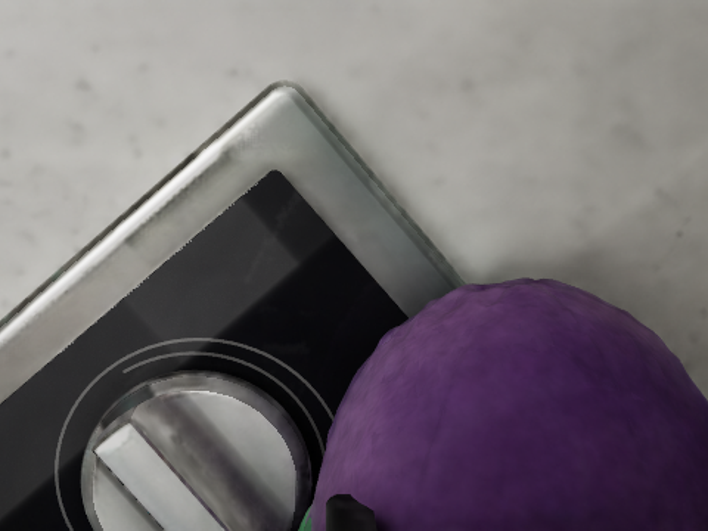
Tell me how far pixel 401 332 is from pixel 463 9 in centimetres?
6.1

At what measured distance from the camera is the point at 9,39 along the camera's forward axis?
188 millimetres

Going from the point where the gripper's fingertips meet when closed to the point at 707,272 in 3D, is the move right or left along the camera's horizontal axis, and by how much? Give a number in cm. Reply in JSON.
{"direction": "right", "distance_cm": 3.9}

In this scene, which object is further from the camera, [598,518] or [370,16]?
[370,16]

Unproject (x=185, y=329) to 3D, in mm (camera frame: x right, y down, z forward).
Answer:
(-31, 12, 194)

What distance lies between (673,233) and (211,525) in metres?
0.099

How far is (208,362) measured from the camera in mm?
195

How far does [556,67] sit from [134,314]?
8.8cm

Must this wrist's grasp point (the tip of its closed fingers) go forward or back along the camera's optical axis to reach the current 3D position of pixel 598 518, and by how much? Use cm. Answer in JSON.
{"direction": "back", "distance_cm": 2.3}

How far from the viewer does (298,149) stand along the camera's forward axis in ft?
0.623

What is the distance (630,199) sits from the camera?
7.85 inches

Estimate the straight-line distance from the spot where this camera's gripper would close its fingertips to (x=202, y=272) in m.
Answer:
0.073

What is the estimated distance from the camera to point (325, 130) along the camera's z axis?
0.190 m

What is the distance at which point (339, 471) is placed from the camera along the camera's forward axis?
16.6 centimetres

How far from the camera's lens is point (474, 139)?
0.643 feet

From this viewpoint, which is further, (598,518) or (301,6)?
(301,6)

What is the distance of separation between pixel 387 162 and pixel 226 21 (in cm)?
3.8

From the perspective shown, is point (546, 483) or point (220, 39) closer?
point (546, 483)

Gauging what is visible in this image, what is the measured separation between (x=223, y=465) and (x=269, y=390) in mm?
16

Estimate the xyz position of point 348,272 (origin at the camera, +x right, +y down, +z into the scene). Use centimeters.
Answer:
(-0.1, 0.1, 19.4)

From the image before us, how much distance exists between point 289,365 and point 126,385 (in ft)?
0.099

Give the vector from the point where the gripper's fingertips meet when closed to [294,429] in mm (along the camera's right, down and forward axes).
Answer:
(-39, -13, 24)

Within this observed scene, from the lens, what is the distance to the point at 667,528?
0.147 meters

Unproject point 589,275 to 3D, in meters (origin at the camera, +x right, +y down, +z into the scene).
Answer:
(0.044, 0.002, 0.202)

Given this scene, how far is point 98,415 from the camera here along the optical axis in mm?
196
